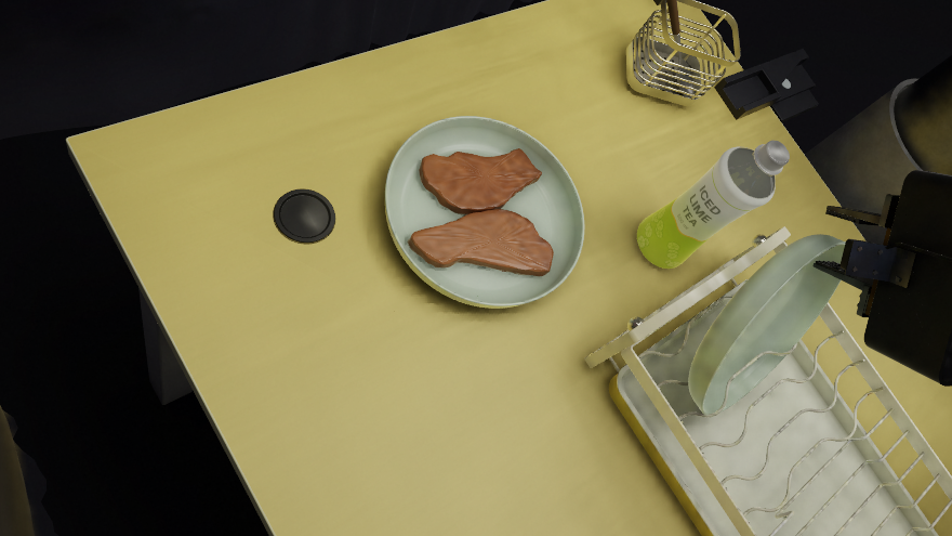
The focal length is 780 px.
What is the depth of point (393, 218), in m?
0.732
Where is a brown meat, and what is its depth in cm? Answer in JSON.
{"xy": [458, 175], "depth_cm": 77.1}
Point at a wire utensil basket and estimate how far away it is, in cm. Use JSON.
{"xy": [656, 78], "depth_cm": 90.7}
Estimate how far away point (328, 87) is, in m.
0.773
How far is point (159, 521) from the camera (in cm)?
120.6
